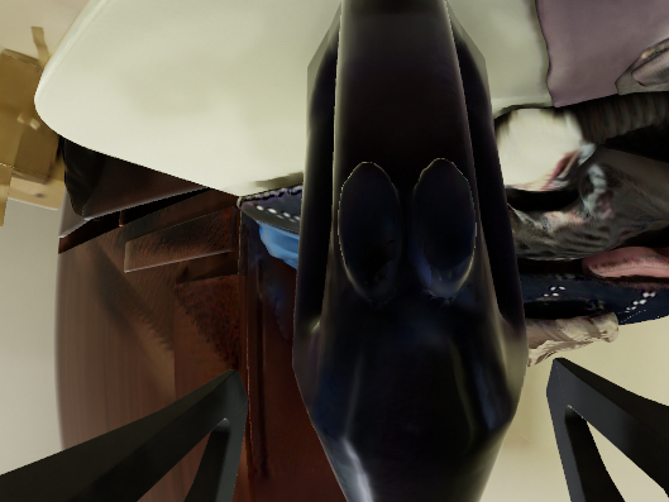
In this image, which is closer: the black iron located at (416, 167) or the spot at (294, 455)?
The black iron located at (416, 167).
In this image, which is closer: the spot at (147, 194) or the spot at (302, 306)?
The spot at (302, 306).
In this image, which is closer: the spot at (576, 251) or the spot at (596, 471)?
The spot at (596, 471).
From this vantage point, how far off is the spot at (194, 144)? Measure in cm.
About 30.3 centimeters.
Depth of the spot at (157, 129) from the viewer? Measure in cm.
About 27.5 centimeters.
